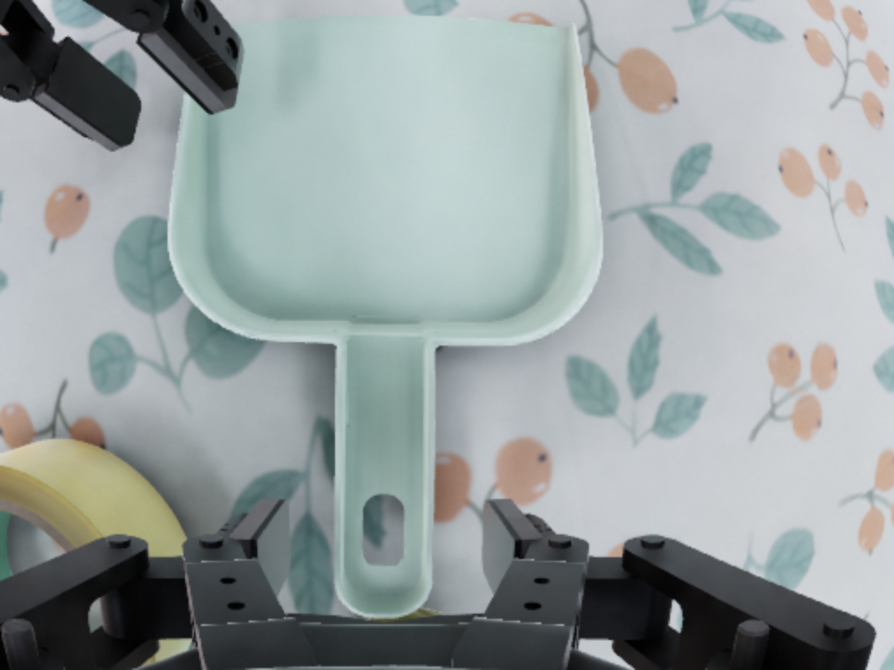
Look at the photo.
fingertip distance (the green dustpan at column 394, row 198)	11 centimetres
tool tip to the point at column 492, row 434 along axis	4 centimetres
depth reading for the point at column 849, row 247	19 centimetres
sideways and up-down end effector shift to the point at column 849, row 247	20 centimetres right, 9 centimetres up
TCP lateral offset to the point at column 492, row 434	4 centimetres right
